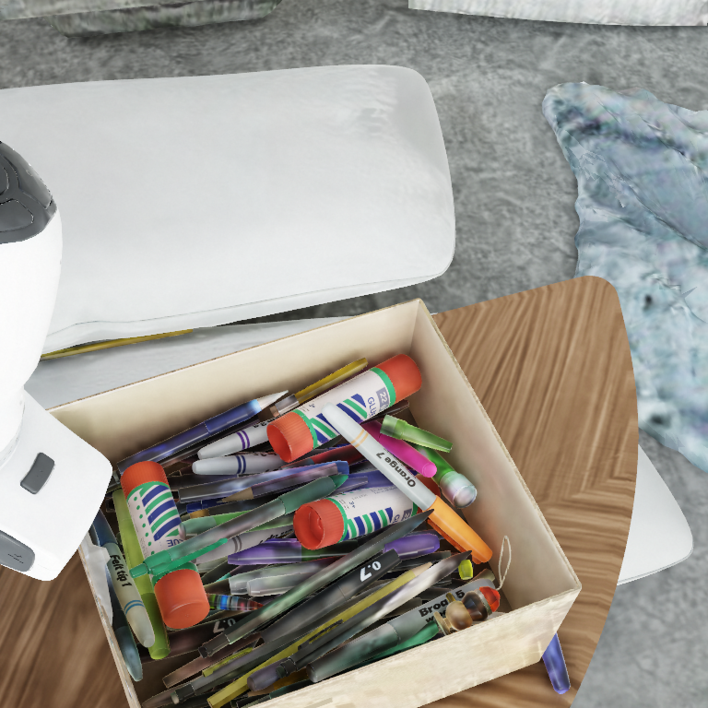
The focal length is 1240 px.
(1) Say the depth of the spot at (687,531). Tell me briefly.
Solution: The camera is 1.24 metres from the spot at (687,531).
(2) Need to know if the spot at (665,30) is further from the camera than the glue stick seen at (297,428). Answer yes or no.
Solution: Yes
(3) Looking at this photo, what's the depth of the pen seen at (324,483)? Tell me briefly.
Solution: Close to 0.71 metres.
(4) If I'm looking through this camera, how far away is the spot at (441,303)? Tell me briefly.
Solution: About 1.49 metres.
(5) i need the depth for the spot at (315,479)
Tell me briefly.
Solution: It's 0.71 metres away.
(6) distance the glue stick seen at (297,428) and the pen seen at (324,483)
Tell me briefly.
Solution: approx 0.04 metres
